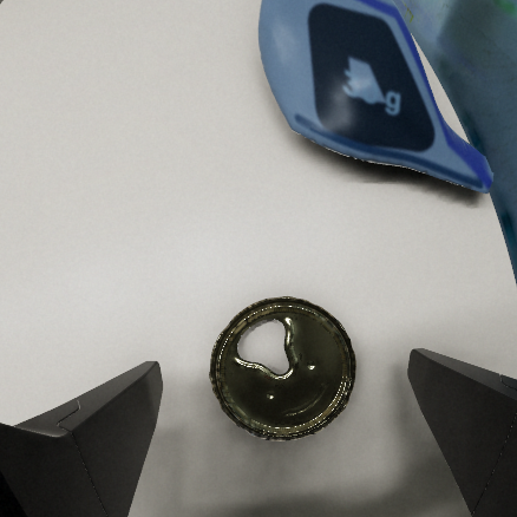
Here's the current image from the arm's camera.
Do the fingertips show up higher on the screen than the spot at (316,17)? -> No
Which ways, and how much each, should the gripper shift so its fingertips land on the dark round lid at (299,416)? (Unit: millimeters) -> Right by 6 mm, down by 22 mm and forward by 6 mm
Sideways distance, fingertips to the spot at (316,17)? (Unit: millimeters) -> Right by 15 mm
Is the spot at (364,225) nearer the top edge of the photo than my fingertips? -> Yes
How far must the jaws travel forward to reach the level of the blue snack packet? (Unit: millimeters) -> Approximately 33 mm
